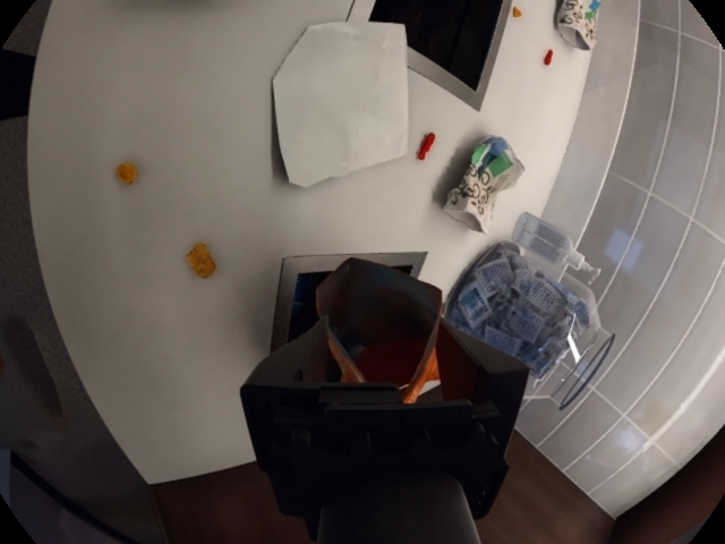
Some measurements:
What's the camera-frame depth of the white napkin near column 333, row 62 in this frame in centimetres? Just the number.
17.0
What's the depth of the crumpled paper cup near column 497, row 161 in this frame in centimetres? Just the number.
27.9
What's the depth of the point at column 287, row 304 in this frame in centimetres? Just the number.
26.7
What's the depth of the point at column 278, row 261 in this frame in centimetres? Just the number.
23.8
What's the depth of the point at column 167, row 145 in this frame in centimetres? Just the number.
14.2
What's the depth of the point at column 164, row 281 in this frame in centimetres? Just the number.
18.5
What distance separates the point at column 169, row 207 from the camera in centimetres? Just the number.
16.3
